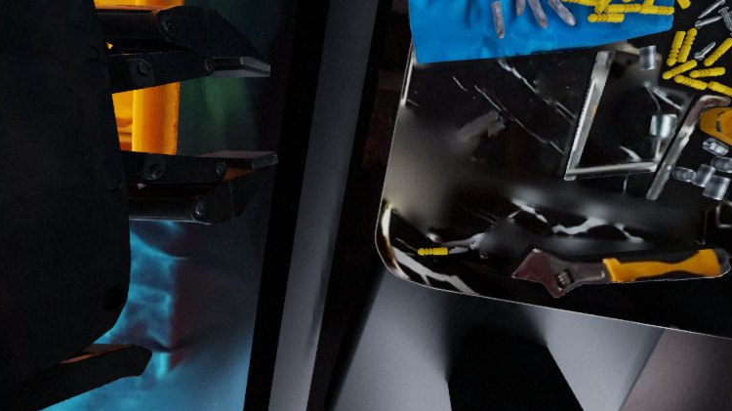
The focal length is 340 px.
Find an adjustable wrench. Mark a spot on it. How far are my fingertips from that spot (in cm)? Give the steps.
Where the fingertips would meet: at (246, 115), depth ~ 16.0 cm
Adjustable wrench: at (533, 263), depth ~ 26.2 cm
Ahead = object depth - fingertip depth = 26.2 - 16.0 = 10.2 cm
Right of the fingertips ~ 16.8 cm
Down from the fingertips ~ 9.6 cm
Total distance = sqrt(ahead**2 + right**2 + down**2) = sqrt(10.2**2 + 16.8**2 + 9.6**2) = 21.9 cm
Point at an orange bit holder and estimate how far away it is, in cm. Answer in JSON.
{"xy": [717, 122], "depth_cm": 24.4}
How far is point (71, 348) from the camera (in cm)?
5.5
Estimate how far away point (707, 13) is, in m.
0.241
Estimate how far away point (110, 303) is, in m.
0.064
